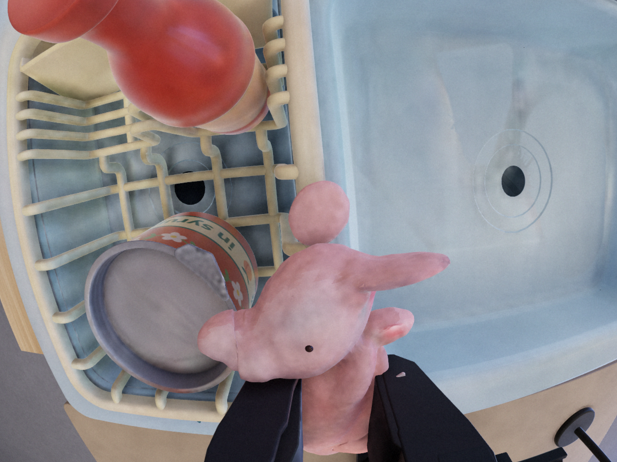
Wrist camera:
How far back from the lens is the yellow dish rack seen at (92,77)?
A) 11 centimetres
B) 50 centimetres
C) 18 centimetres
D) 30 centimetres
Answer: A
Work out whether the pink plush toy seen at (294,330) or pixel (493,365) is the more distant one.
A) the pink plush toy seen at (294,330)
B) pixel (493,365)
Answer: B
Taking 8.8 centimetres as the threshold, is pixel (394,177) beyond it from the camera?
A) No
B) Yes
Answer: B
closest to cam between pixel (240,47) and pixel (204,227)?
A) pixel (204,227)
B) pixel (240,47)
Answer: B
